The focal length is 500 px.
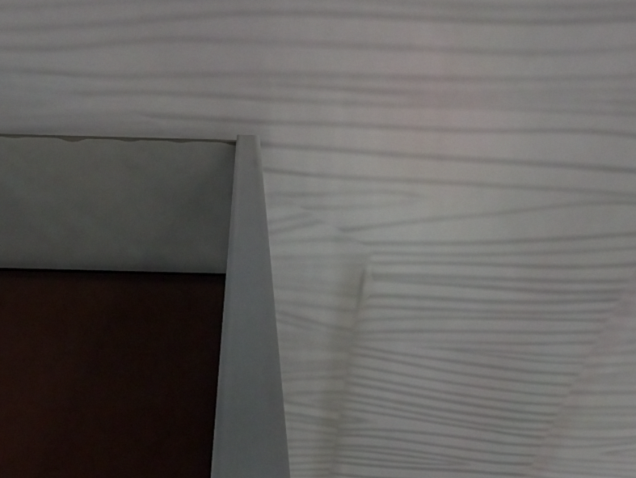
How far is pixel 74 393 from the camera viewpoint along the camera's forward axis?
0.176m

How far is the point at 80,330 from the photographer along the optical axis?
0.692ft

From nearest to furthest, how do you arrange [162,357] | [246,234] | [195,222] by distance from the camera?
[246,234], [162,357], [195,222]

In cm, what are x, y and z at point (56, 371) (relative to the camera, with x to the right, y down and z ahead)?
(-10.7, 5.4, 18.5)

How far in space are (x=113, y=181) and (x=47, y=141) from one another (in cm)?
3.7

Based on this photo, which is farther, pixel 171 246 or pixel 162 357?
pixel 171 246

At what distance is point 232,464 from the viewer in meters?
0.068

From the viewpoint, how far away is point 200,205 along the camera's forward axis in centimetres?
25.4

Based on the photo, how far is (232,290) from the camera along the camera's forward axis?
110 mm

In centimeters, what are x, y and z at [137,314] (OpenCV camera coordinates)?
(-8.9, 3.6, 22.8)

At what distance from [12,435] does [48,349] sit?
4.8cm

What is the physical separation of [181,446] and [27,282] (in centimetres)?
14.3

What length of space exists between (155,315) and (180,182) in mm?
69

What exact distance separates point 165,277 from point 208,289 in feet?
0.089

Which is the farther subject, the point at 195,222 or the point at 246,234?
the point at 195,222

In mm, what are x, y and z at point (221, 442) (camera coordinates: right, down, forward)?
(-15, 30, 71)

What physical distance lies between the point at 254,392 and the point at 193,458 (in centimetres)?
9.5

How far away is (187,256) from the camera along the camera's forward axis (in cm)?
26.5

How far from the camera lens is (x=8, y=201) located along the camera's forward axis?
23.7cm

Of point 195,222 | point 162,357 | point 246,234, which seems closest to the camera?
point 246,234

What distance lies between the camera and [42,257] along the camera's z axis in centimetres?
25.3

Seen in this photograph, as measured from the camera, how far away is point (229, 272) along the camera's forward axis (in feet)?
0.386
